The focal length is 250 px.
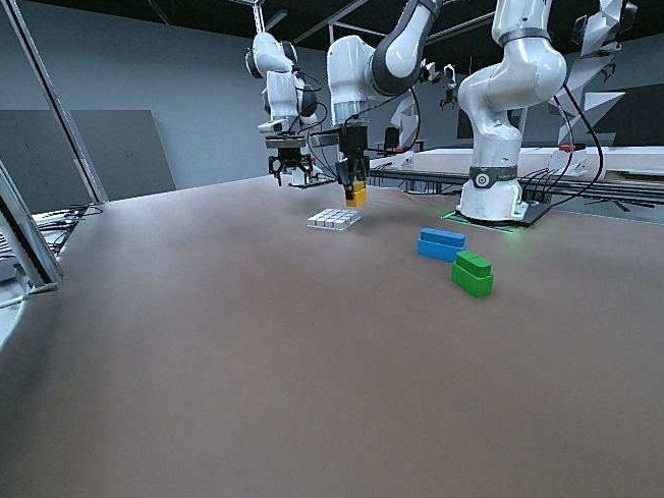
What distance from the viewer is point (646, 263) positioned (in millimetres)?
433

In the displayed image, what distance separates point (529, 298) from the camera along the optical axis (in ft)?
1.27

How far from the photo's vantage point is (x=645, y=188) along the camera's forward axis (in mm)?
906

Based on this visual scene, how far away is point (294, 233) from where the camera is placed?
762mm

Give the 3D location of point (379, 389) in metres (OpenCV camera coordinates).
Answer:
(0.055, 0.155, 0.286)

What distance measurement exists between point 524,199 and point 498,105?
1083mm

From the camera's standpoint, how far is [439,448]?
229mm

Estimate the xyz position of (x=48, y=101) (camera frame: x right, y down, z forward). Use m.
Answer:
(-1.372, -0.728, 1.271)

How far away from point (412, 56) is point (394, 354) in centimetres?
52.8

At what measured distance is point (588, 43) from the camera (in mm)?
989

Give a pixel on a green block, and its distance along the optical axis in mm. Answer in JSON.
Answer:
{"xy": [478, 272], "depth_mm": 387}

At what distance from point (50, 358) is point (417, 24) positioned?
0.81 m

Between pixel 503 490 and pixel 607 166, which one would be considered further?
pixel 607 166

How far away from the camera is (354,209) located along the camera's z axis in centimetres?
93.9

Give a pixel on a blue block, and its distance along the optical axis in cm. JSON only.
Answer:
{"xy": [448, 243], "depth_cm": 50.0}

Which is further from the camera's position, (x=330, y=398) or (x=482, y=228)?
(x=482, y=228)

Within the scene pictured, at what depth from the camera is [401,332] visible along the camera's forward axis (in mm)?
357

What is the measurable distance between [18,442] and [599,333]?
2.210ft

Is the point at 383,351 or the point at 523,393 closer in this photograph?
the point at 523,393
